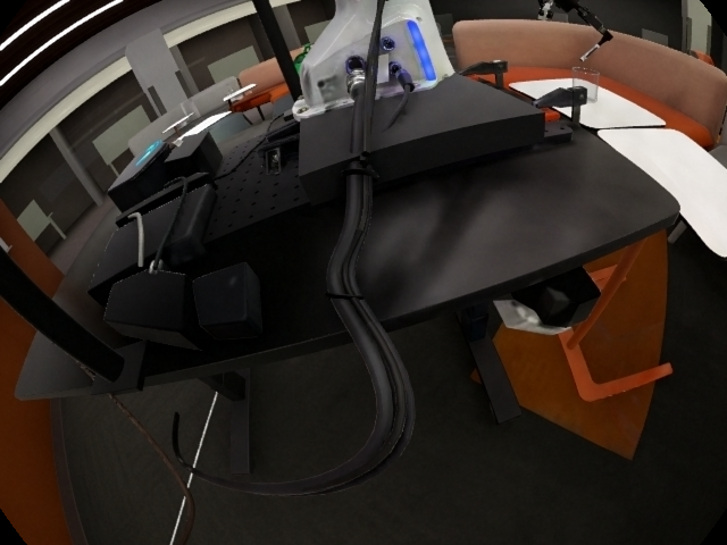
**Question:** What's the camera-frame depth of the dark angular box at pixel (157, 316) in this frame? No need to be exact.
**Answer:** That's 20 cm.

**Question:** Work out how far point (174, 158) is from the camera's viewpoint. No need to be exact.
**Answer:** Maybe 41 cm.

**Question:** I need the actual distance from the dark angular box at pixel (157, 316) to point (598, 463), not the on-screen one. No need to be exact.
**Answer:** 101 cm

